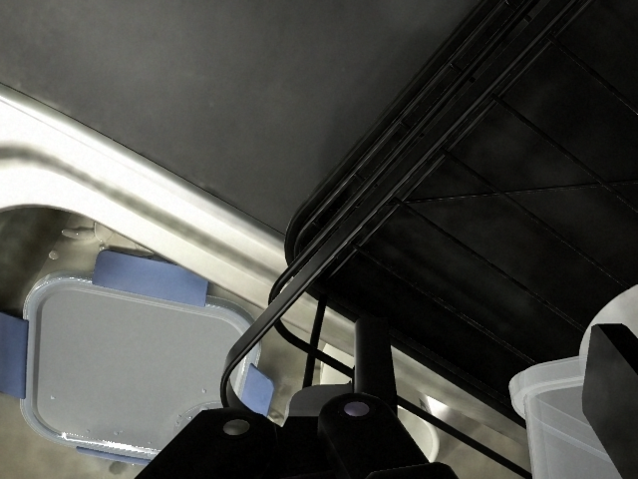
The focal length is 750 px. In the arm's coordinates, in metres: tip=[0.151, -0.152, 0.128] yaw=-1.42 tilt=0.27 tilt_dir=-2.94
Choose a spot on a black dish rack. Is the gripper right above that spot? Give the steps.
Black dish rack: at (473, 98)
Spot straight below the gripper: (418, 86)
Gap right in the image ≈ 0.001 m
Gap up in the image ≈ 0.038 m
Image right, in the arm's axes = (cos(yaw), sin(yaw)) = (cos(-1.42), sin(-1.42)) = (0.150, -0.989)
Image up, in the arm's axes = (-sin(yaw), cos(yaw)) = (0.989, 0.150)
Move = gap right × image right + gap up × image up = 0.001 × (0.150, -0.989) + 0.038 × (0.989, 0.150) = (0.038, 0.005) m
New position = tip + move = (0.151, -0.152) + (0.038, 0.005) = (0.189, -0.147) m
Length of the move = √(0.038² + 0.005²) = 0.038 m
Lined up (within 0.02 m)? 0.038 ≥ 0.02, so no
